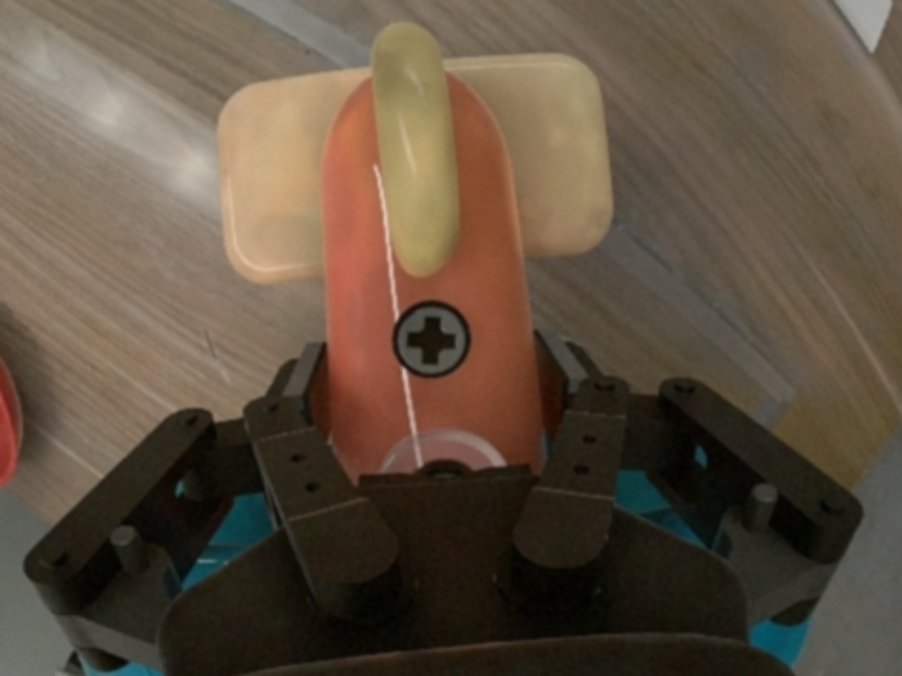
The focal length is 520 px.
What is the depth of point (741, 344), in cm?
31.1
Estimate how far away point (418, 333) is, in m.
0.111
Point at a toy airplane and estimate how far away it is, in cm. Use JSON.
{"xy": [494, 169], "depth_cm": 11.7}
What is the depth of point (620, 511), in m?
0.070
